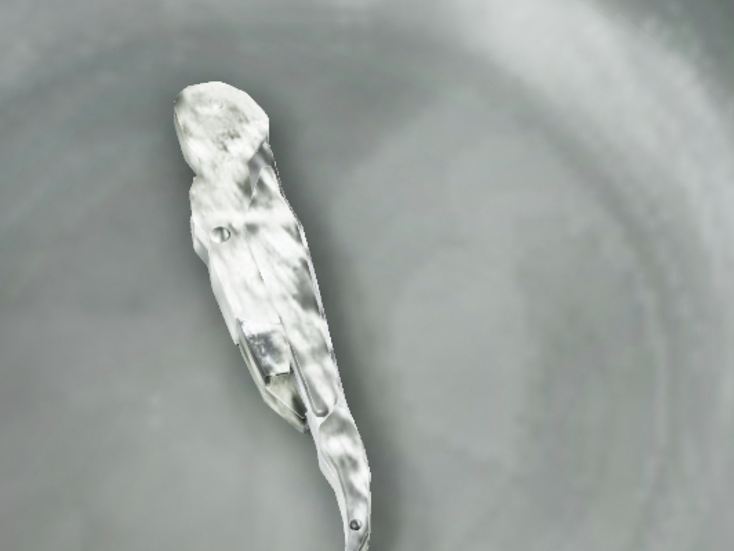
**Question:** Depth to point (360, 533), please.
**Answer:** 46.3 centimetres

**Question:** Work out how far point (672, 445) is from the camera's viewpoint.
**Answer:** 49.4 centimetres

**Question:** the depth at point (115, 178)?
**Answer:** 52.1 centimetres

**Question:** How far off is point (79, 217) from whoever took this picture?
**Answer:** 51.5 centimetres

